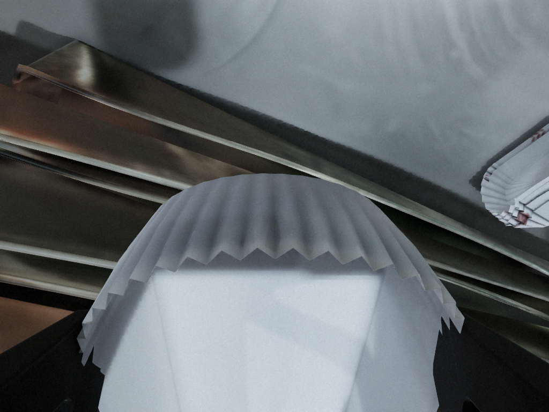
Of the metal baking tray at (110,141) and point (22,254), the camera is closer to point (22,254).
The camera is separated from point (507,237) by 55.6 cm.
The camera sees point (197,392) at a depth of 15.3 cm.
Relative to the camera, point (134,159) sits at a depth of 33.7 cm.
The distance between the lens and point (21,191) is 28.7 cm.
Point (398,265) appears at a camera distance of 7.7 cm.
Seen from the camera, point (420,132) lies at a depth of 46.1 cm.
